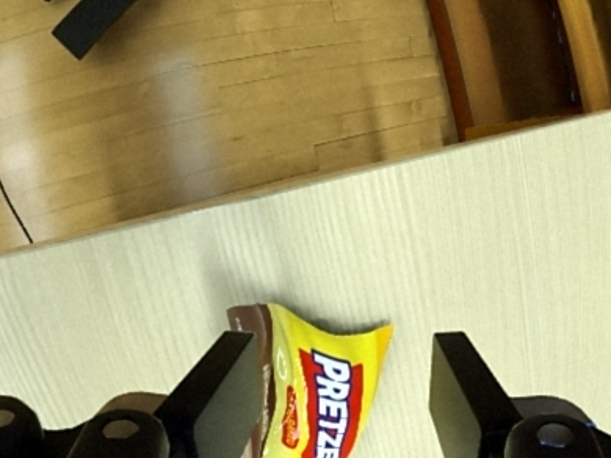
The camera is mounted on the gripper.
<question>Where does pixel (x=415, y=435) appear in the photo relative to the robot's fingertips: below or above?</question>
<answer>below</answer>
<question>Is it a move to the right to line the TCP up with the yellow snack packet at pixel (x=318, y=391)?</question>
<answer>no</answer>
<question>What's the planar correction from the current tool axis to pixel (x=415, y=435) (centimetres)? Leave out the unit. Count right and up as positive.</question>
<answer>4.7, -14.4</answer>
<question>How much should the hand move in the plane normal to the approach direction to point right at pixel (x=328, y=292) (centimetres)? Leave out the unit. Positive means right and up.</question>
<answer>-1.1, -2.4</answer>
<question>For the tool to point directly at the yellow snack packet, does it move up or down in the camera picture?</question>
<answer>down</answer>
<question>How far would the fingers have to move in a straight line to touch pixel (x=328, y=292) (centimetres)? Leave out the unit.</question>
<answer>13.7</answer>
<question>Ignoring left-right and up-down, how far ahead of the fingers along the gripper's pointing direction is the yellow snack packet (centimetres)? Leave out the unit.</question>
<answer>9.8</answer>
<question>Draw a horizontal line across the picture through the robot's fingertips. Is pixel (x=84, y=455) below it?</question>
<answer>yes</answer>
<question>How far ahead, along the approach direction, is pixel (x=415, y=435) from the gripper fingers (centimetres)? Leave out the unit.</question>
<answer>15.9</answer>
